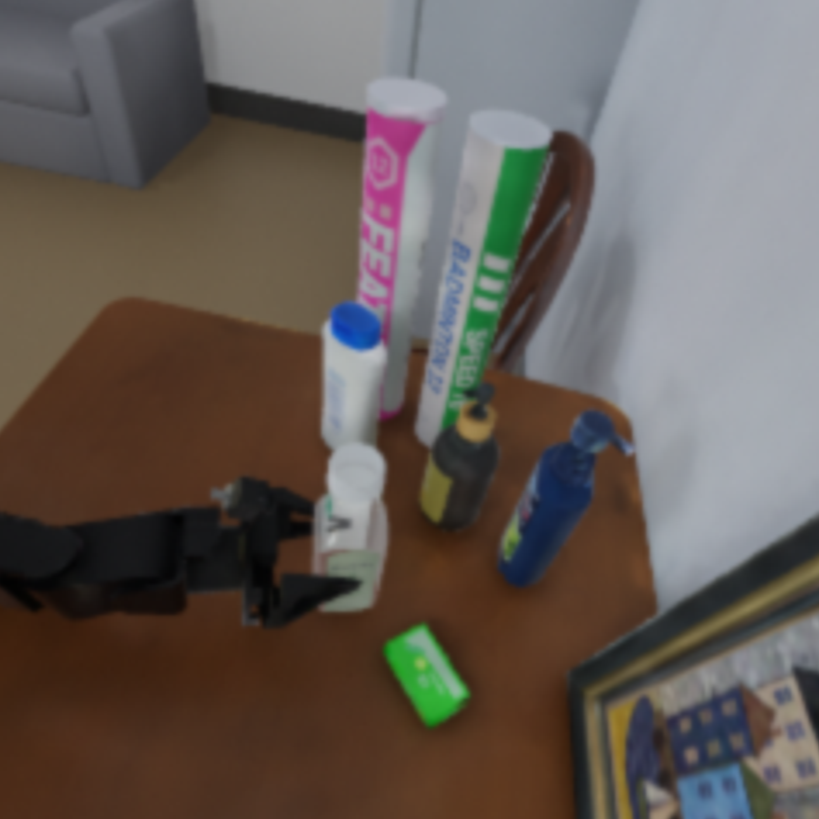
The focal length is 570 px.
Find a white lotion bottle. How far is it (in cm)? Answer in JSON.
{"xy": [354, 340], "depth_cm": 57.6}
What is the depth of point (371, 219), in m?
0.560
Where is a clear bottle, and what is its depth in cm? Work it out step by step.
Location: (354, 533)
Opposite edges: (315, 549), (386, 549)
Span in the image = 386 - 315 = 71 px
True span ≈ 5.9 cm
Distance = focal length · true span / span in the image = 570 · 5.9 / 71 = 47.4 cm
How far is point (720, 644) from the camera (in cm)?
40.8
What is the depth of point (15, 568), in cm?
42.5
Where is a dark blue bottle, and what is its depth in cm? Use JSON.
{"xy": [547, 520], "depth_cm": 53.0}
